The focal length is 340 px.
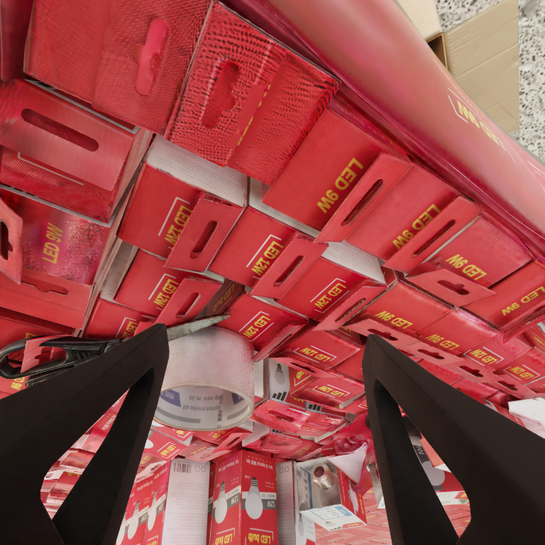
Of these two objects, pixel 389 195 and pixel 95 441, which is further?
pixel 95 441

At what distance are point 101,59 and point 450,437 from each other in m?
0.171

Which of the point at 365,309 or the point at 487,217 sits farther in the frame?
the point at 365,309

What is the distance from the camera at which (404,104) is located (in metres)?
0.167

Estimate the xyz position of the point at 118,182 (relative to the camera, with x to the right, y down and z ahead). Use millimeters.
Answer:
(-80, -47, 179)

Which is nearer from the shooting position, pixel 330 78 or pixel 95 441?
pixel 330 78

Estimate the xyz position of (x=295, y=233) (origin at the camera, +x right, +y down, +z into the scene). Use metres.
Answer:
(0.014, -0.024, 0.207)

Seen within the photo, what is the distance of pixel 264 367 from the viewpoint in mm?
388

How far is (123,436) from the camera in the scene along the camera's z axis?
3.72 inches

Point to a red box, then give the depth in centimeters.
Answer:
(386, 236), 20.7 centimeters

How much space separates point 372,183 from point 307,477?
1.514 feet

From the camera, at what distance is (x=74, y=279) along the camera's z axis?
22.5cm

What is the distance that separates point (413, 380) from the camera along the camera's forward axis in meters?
0.080

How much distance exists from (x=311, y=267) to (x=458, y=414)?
0.538 feet

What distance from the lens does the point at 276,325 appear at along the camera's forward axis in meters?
0.267

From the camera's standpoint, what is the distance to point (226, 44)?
5.29 inches

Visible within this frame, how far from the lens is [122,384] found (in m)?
0.084

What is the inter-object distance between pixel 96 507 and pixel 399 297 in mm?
214
